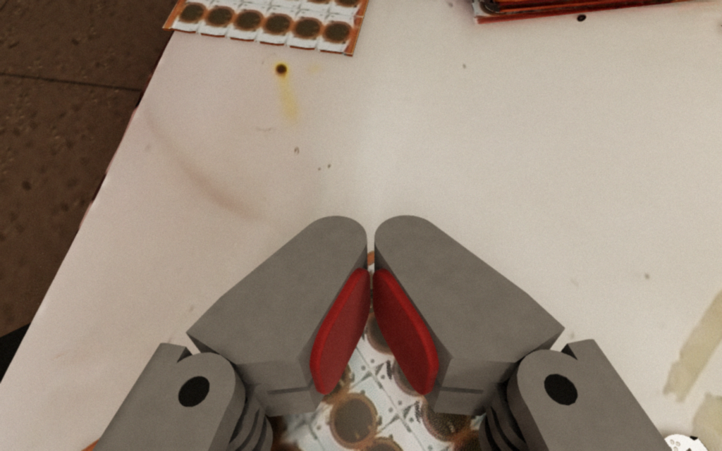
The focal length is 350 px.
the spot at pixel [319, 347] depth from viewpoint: 8.1 centimeters
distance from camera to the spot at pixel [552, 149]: 17.7 centimeters
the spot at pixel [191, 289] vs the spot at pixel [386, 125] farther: The spot at pixel [386, 125]
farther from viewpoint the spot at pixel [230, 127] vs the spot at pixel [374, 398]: The spot at pixel [230, 127]
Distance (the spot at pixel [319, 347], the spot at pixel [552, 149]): 15.8 centimeters
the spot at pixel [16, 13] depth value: 135.4 centimeters
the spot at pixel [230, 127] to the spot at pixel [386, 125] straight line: 8.3 centimeters
